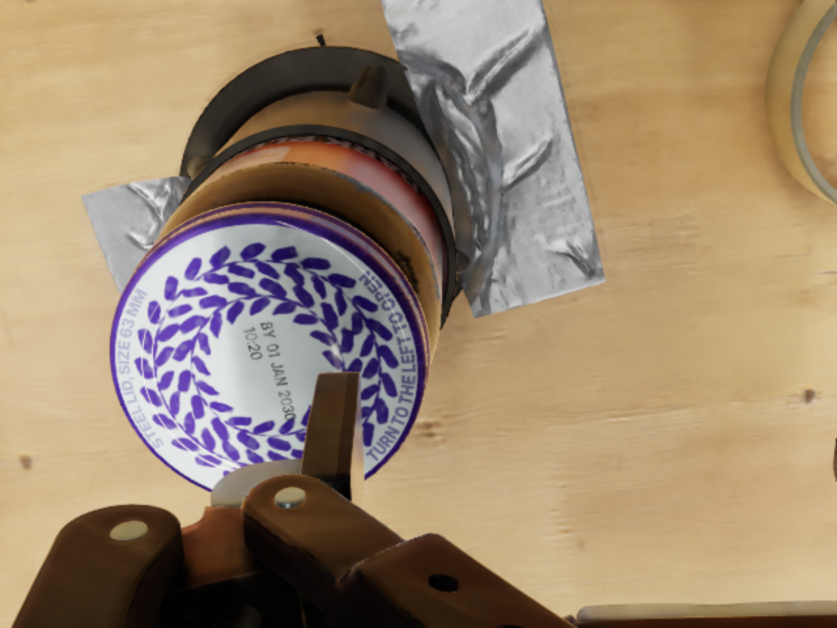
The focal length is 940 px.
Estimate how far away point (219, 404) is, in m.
0.196
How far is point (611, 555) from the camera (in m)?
0.364
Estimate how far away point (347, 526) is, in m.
0.106
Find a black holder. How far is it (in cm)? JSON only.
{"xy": [381, 113], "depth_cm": 28.1}
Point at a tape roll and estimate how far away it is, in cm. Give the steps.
Location: (784, 139)
Endpoints: (800, 4), (800, 182)
Span in pixels = 182 − 4 = 178 px
Physical span ≈ 5.5 cm
Distance = focal length × physical span / span in pixels = 940 × 5.5 / 178 = 29.0 cm
